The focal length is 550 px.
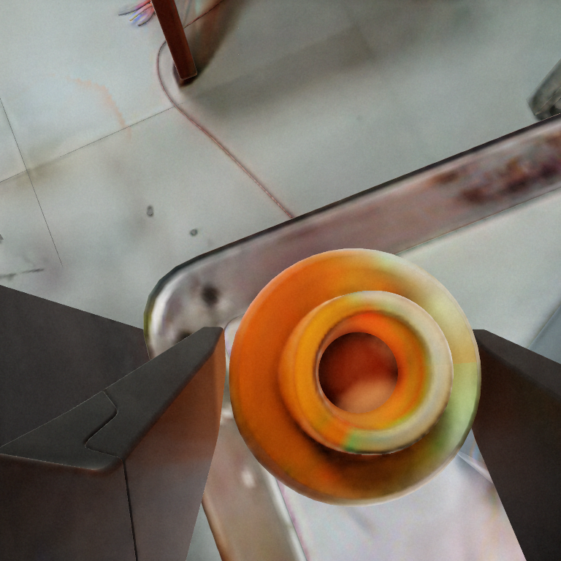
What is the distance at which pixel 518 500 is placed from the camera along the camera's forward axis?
85 millimetres

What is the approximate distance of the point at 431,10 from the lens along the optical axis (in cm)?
93.5

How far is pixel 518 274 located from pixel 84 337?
0.395 meters

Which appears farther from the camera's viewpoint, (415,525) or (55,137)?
(55,137)

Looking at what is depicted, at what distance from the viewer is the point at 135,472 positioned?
0.204ft

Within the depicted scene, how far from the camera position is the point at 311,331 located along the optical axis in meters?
0.071

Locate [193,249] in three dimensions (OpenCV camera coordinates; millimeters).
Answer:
(-137, -49, 871)

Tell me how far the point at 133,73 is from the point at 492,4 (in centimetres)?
62.1

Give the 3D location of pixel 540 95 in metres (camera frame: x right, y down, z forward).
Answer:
(0.409, -0.291, 0.864)

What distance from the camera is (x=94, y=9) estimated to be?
94.6cm

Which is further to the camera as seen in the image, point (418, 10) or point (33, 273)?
point (418, 10)

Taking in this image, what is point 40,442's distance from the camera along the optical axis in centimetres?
6.2

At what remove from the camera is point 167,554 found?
0.075m

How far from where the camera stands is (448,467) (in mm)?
183

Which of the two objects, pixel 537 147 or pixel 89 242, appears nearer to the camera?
pixel 537 147

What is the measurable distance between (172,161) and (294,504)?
78.5 cm

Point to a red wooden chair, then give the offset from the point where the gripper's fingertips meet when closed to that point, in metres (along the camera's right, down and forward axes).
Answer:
(177, 46), offset (-0.166, -0.370, 0.723)

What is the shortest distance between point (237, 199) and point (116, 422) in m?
0.833

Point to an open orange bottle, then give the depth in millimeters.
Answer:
[366,381], 84 millimeters
